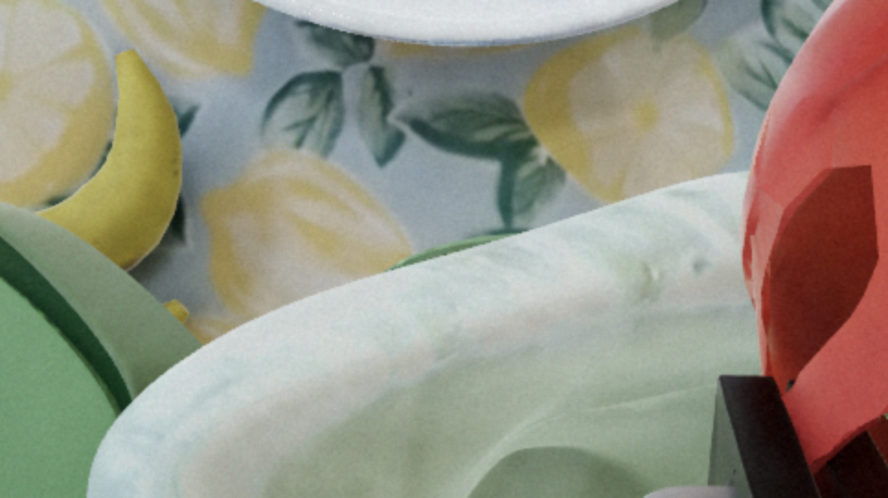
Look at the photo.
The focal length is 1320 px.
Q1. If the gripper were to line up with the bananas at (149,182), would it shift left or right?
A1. Left.

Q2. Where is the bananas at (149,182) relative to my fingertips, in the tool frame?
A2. Left by 16.2 cm / down by 3.2 cm / forward by 27.1 cm.

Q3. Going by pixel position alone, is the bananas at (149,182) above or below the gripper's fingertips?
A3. Above.

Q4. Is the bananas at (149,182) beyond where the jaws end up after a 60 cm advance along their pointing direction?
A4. Nope.

